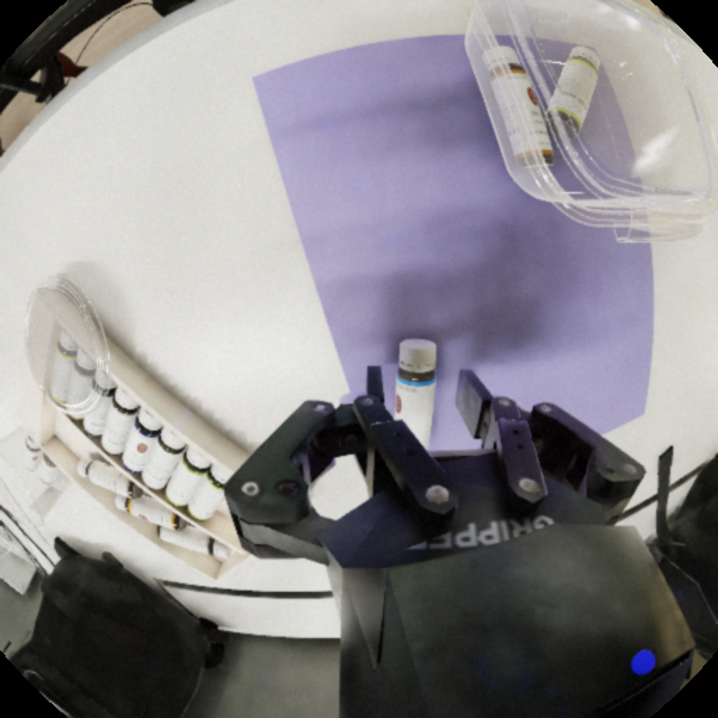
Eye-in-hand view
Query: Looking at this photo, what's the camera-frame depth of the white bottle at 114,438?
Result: 200 mm or so.
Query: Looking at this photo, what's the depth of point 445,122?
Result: 147 mm or so.
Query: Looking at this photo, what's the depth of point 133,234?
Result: 171 mm or so.
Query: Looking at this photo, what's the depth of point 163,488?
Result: 228 mm or so.
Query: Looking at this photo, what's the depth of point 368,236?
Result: 173 mm or so.
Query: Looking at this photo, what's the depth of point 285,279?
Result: 184 mm or so.
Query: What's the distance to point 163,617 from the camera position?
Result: Maybe 298 mm.
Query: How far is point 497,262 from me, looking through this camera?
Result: 177 mm or so.
